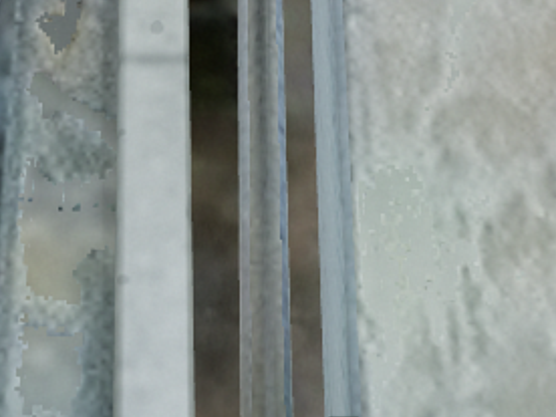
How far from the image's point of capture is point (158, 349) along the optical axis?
0.630 ft

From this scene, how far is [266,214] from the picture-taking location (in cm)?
22.1

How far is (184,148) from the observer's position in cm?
20.6

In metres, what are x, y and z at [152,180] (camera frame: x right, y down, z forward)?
(-0.022, -0.005, 0.203)

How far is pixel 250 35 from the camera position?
0.235m

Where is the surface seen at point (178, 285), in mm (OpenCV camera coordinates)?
(-17, 13, 196)

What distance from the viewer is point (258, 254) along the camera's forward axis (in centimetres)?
21.8

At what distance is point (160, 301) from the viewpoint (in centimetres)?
19.5

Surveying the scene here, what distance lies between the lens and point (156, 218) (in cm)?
20.0

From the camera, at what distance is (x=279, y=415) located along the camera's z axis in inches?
8.18

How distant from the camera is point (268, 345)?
0.695 feet

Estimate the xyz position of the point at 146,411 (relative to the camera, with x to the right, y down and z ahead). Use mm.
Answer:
(-21, 32, 188)

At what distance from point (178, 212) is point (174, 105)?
2.0 centimetres
